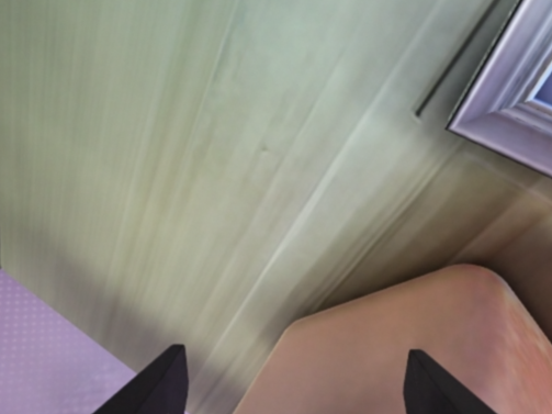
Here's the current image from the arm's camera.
**Answer this for the image: the spot at pixel (200, 387) closer to the camera than the spot at pixel (82, 78)?
A) No B) Yes**
A)

**Work out how far the spot at pixel (109, 279) is from the camera's viewpoint.
A) 44.4 cm B) 8.7 cm C) 15.0 cm D) 25.8 cm**
A)

**What's the depth of the spot at pixel (233, 403) in this frame?
A) 22.3 cm B) 45.9 cm C) 94.6 cm**
B)

**Looking at this photo, is the spot at pixel (258, 314) or the spot at pixel (497, 191) farther from where the picture was taken?
A) the spot at pixel (258, 314) B) the spot at pixel (497, 191)**
A)

**Estimate the camera's range to the spot at pixel (240, 324).
A) 84.1 cm B) 17.5 cm C) 38.3 cm D) 8.0 cm**
C)

**How long would a straight line from the spot at pixel (109, 279) to the spot at pixel (240, 324) be?
A) 15.3 cm B) 8.1 cm**
A)

